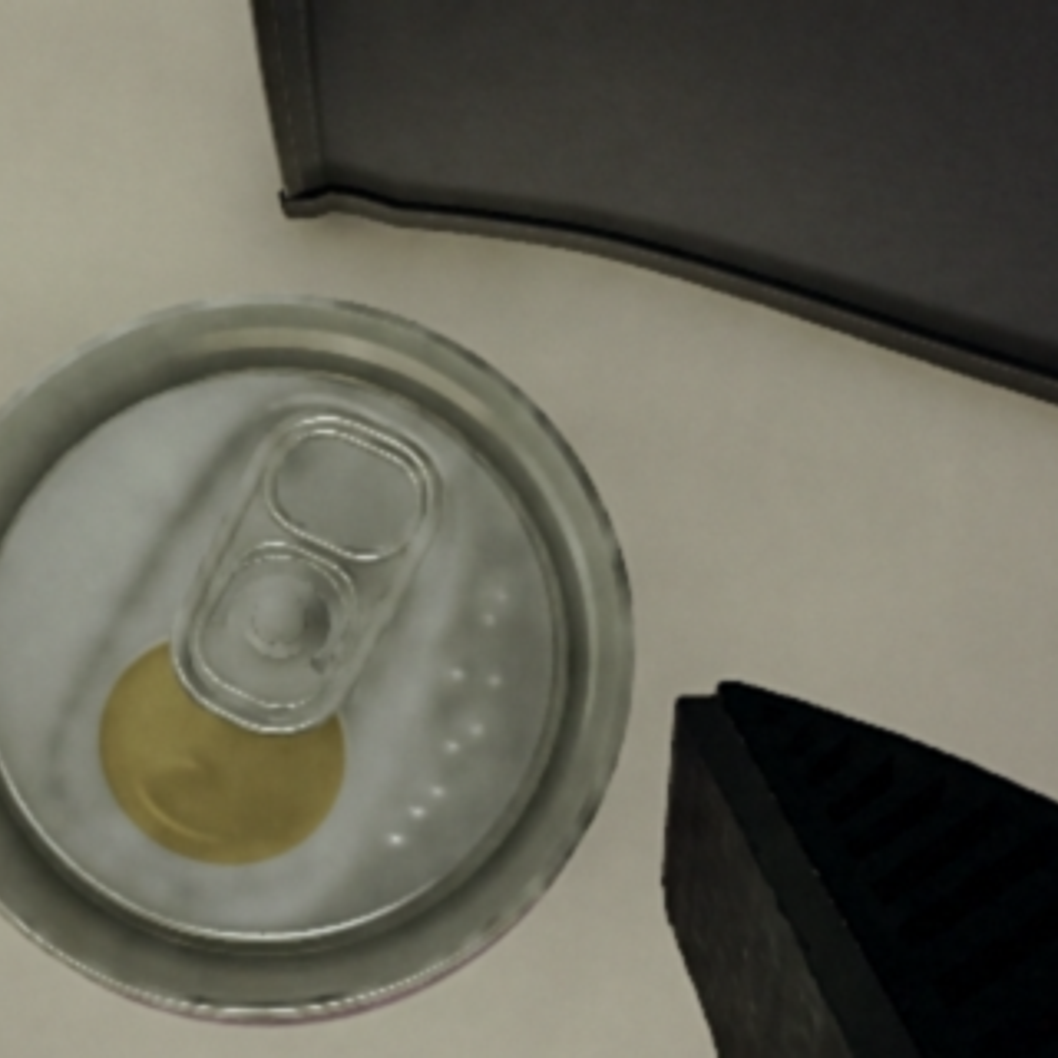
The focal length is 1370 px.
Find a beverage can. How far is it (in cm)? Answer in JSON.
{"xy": [269, 606], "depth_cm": 10.4}
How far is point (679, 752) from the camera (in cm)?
12.0
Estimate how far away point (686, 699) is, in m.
0.121
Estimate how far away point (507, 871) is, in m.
0.098
